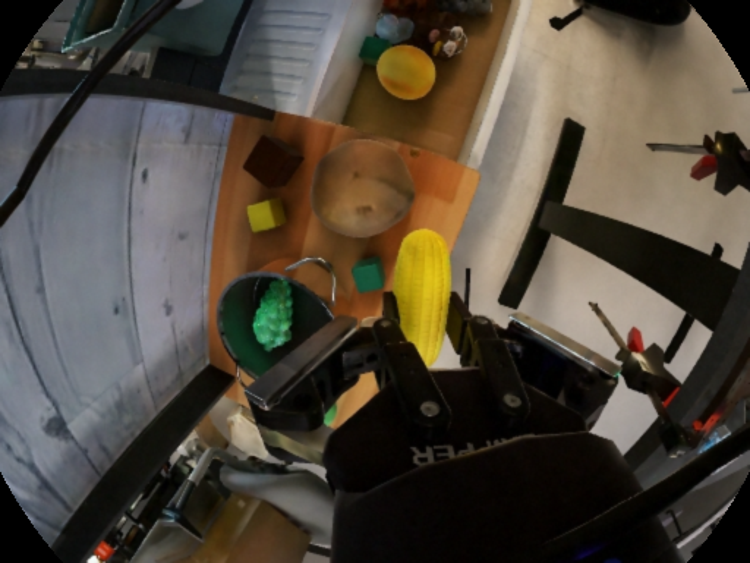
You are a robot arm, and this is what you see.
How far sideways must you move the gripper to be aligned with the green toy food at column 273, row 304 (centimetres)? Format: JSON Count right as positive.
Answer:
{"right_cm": -12.6}
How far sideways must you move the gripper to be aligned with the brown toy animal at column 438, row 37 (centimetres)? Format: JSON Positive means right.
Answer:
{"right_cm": 4.3}
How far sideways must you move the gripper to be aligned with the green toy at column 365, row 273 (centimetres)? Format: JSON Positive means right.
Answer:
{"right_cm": -3.4}
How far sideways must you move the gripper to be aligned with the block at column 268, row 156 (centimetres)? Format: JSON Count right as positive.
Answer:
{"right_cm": -11.5}
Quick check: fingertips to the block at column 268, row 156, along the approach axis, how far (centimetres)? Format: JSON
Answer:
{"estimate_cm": 8.3}
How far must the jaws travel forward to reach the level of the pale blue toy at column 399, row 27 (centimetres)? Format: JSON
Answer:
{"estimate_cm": 16.2}
